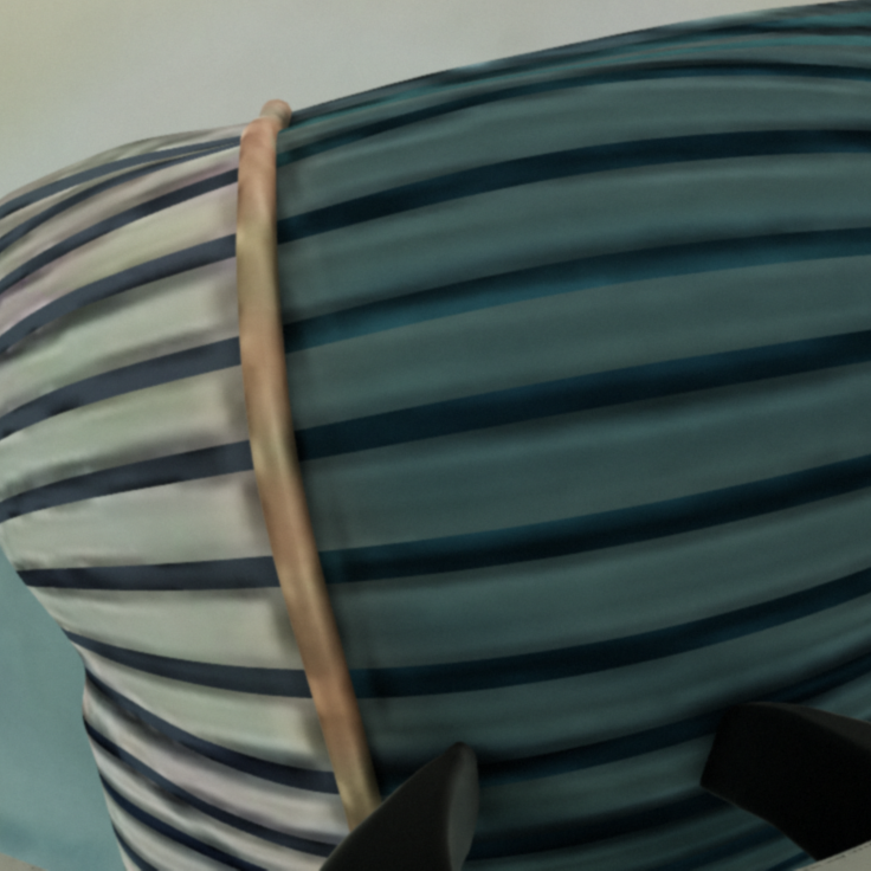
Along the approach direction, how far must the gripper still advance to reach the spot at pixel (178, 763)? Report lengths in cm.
Approximately 1.2 cm.
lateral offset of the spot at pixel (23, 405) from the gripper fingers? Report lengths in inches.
Approximately 6.8 in left.
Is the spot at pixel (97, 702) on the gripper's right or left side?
Left.
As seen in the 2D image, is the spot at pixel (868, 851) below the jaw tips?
Yes.
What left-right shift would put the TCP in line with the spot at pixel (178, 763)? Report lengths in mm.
For the spot at pixel (178, 763): 117 mm left.
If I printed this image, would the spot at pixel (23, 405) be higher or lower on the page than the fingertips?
In the image, the spot at pixel (23, 405) appears higher than the fingertips.
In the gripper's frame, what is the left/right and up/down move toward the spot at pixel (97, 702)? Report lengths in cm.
Go 16.3 cm left and 1.3 cm down.
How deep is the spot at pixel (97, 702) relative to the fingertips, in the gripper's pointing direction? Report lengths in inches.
Roughly 1.5 in.
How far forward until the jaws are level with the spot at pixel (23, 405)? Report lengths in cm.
0.8 cm or so.
